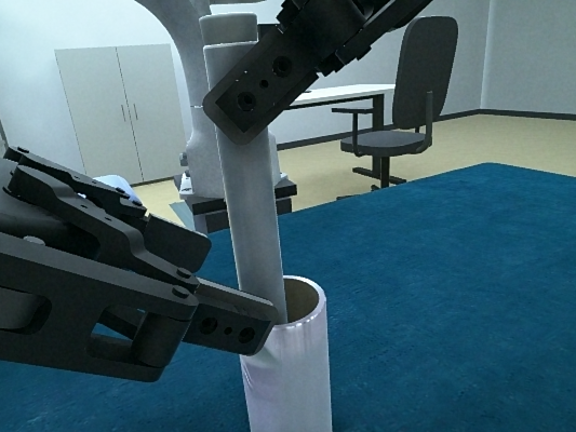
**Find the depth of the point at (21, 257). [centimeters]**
About 8.5 centimetres from the camera.

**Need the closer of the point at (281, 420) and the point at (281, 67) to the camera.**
The nearer one is the point at (281, 67).

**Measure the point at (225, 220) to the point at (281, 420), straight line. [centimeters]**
Estimated: 43.5 centimetres.

